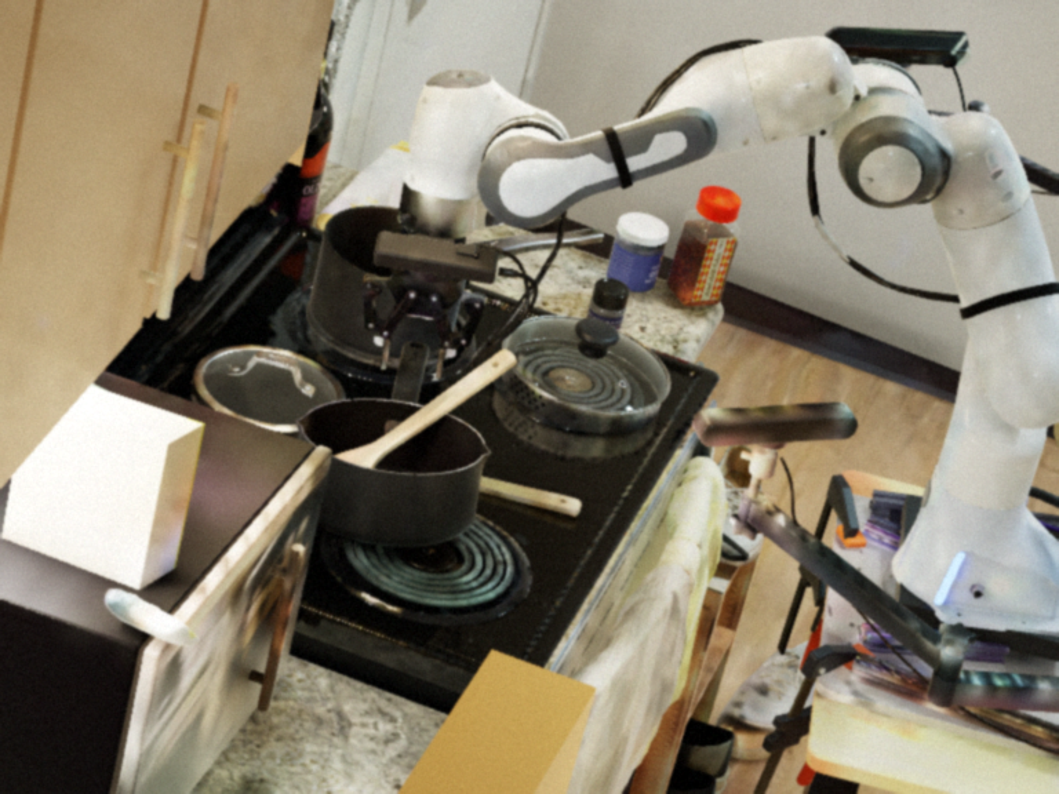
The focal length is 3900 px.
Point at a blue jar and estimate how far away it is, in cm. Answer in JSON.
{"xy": [641, 268], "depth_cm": 496.2}
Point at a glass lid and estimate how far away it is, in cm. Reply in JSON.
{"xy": [592, 374], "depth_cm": 458.1}
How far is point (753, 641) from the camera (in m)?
5.91
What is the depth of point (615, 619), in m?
4.56
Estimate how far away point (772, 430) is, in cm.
397.5
